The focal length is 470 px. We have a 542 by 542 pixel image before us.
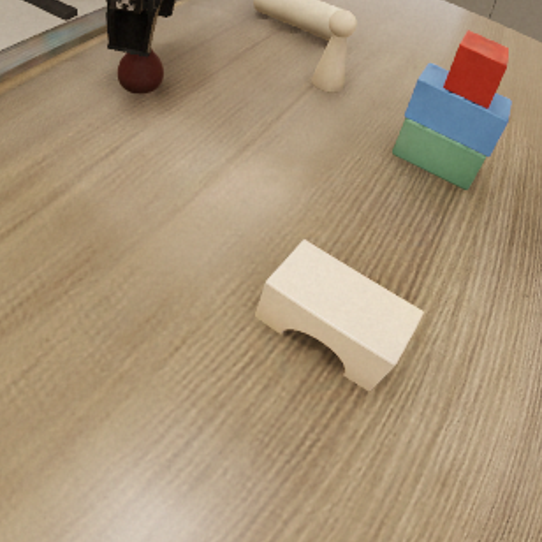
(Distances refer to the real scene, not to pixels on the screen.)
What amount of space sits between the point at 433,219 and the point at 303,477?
0.531ft

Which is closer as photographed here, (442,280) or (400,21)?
(442,280)

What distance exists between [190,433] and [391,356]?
8.0cm

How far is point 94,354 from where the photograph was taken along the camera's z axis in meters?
0.185

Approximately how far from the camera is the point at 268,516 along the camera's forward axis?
0.530ft

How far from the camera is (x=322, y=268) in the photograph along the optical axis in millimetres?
194

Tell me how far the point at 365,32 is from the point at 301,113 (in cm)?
16.4

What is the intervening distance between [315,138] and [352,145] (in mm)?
25

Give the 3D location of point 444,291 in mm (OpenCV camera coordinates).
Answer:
(88, 15, 233)

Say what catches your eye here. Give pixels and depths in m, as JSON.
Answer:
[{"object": "green block", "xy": [439, 161], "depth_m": 0.275}, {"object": "natural wood bridge block", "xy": [285, 301], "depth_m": 0.187}, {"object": "blue block", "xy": [474, 134], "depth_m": 0.249}, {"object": "natural wood cylinder", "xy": [277, 4], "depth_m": 0.360}, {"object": "red cube", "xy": [486, 62], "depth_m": 0.216}]

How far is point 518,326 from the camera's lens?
0.741ft

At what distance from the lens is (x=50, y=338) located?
0.184 meters

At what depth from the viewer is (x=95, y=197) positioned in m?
0.230

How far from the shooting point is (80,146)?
249 millimetres

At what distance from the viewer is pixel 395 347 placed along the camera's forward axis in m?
0.178

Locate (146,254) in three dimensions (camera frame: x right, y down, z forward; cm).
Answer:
(-5.8, -0.7, 21.8)

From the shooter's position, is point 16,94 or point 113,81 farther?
point 113,81

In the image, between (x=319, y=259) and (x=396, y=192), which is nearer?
(x=319, y=259)
